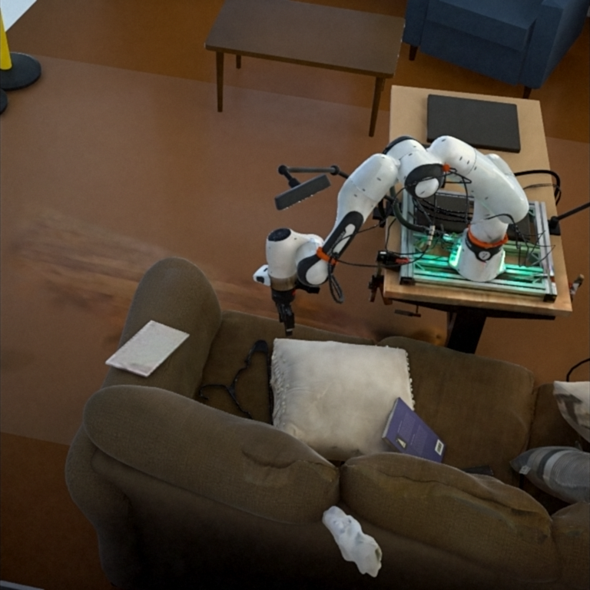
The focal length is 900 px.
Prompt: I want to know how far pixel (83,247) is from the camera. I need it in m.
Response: 3.99 m

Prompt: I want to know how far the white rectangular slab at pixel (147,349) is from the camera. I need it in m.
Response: 2.64 m

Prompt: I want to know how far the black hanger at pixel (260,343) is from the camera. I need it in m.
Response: 3.03 m

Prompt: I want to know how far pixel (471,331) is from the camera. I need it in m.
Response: 3.03 m

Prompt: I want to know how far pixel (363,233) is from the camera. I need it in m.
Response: 4.17 m

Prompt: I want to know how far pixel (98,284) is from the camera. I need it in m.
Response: 3.85 m

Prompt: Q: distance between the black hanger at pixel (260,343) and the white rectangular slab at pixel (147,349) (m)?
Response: 0.50 m

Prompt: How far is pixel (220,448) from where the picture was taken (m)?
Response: 2.31 m

